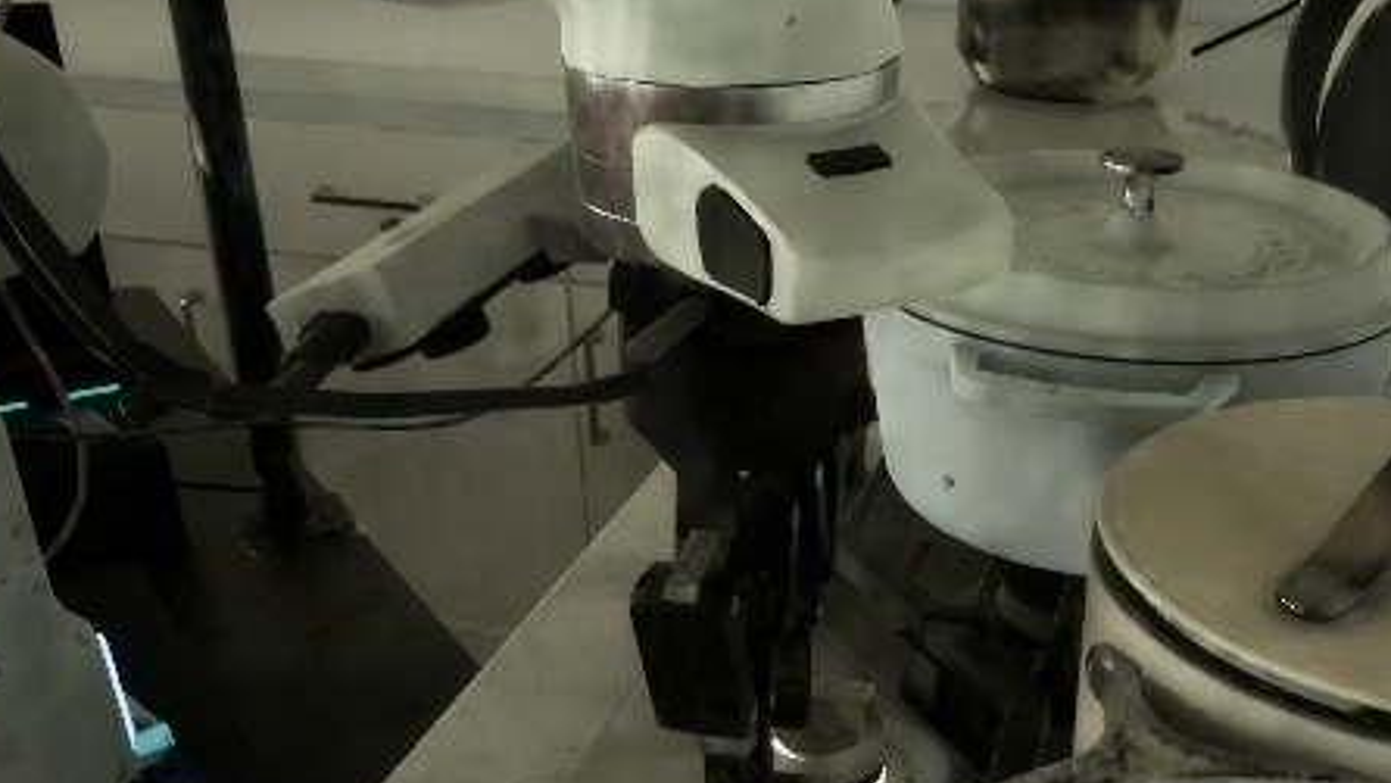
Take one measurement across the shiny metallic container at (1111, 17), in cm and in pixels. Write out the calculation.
True size ≈ 24.1 cm
Opposite edges: (958, 17), (1182, 17)
Size in the image = 1182 − 958 = 224 px
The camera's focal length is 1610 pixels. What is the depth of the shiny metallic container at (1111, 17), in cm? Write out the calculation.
Depth = focal length × true size / size in the image = 1610 × 24.1 / 224 = 173.2 cm
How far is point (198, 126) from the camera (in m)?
1.08
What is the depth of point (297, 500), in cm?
122.6
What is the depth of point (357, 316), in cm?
39.6
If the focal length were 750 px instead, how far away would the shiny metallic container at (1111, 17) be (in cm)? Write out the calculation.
Depth = focal length × true size / size in the image = 750 × 24.1 / 224 = 80.7 cm
